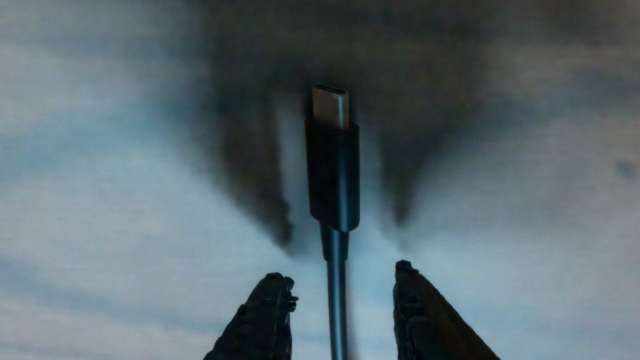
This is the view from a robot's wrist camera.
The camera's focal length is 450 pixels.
- Image vertical correction to aim the fingers at the cable plug at (323,178): up
- sensor-to-cable plug at (323,178) distance (cm): 9
- finger alignment to the point at (574,339) (cm; positive means right and down): (+6, +3)
